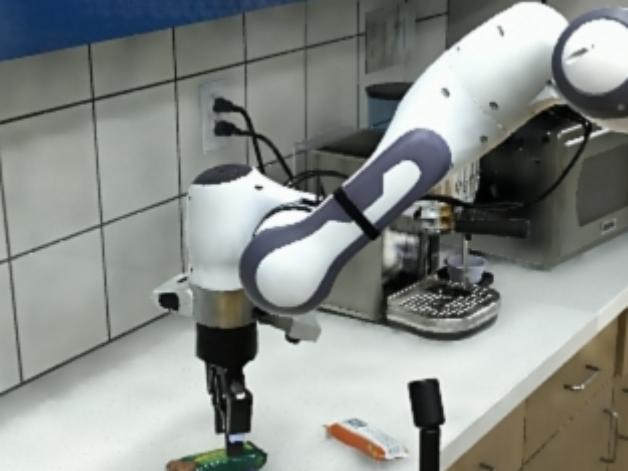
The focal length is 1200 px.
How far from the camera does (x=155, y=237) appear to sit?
79.64 inches

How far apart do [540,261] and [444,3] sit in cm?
79.3

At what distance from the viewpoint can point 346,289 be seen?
2036 mm

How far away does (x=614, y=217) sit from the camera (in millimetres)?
2412

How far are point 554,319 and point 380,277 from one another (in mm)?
312

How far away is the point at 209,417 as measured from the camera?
5.557ft

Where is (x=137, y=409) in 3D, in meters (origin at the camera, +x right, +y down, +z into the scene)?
(-0.255, 0.253, 1.719)

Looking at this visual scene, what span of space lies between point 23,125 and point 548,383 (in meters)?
0.950

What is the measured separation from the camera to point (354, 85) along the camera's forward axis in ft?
8.240

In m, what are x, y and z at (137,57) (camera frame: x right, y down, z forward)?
(-0.283, -0.286, 1.914)

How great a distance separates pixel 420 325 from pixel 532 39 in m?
0.821

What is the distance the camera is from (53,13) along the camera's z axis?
1230 millimetres

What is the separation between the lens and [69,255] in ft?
6.059

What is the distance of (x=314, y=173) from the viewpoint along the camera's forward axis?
152.9cm
